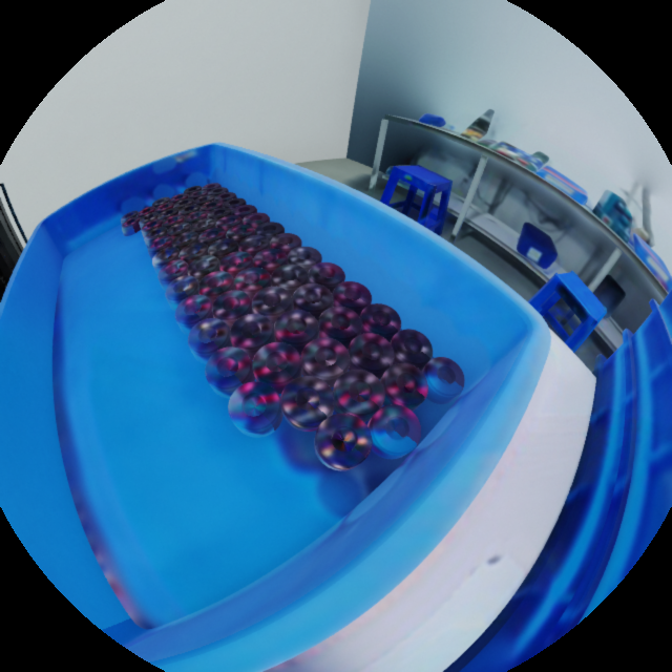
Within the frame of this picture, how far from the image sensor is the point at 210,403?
0.164 m

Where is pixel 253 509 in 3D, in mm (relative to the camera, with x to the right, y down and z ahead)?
(-50, 105, 126)

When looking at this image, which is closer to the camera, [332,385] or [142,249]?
[332,385]

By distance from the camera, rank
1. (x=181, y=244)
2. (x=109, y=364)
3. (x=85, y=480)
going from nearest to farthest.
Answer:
1. (x=85, y=480)
2. (x=109, y=364)
3. (x=181, y=244)

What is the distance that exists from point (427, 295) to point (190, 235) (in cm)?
26.9

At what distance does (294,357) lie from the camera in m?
0.177

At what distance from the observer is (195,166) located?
34.2 cm

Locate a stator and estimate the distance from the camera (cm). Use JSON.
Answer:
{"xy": [376, 320], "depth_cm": 21.5}

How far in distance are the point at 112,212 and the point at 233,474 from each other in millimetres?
449

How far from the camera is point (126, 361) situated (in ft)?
0.562

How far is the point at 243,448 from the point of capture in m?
0.149

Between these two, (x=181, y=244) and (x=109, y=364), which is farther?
(x=181, y=244)

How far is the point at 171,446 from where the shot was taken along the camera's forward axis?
0.140 meters

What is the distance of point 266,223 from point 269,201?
0.113 feet

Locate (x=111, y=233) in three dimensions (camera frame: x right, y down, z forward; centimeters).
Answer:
(-36.8, -16.8, 29.0)

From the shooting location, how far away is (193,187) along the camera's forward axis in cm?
35.7

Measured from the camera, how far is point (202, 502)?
0.123m

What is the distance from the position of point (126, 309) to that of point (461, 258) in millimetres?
304
